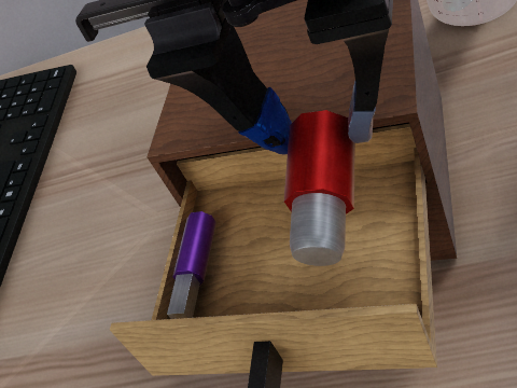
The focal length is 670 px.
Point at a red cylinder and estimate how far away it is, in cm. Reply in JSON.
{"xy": [324, 176], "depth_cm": 28.0}
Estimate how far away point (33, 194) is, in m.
0.615
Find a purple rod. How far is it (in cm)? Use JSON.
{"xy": [195, 263], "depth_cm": 36.1}
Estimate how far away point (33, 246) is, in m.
0.564
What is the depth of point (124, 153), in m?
0.608
